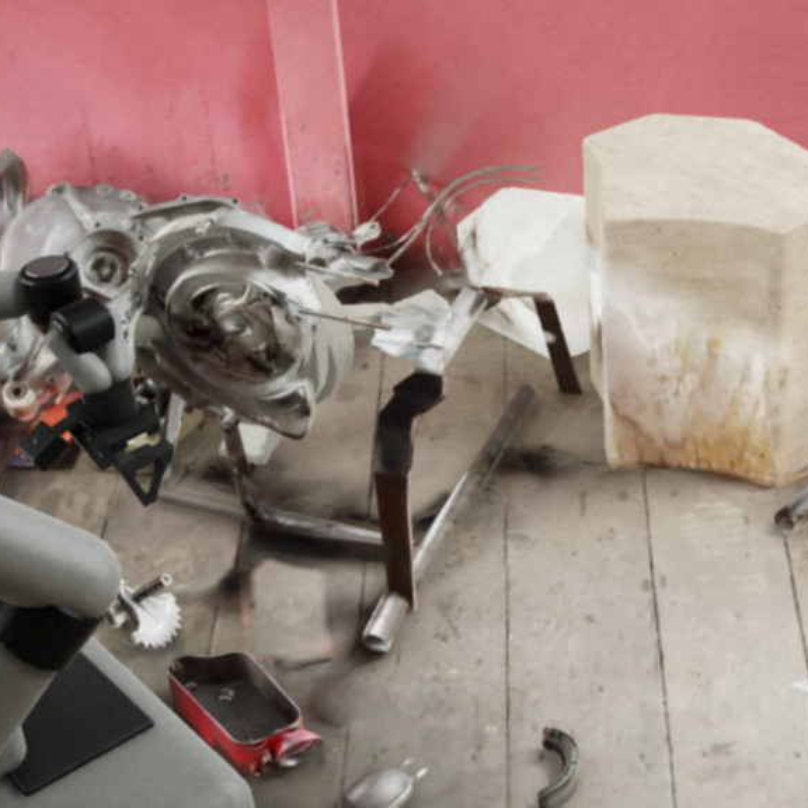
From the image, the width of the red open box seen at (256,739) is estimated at 0.10 metres.
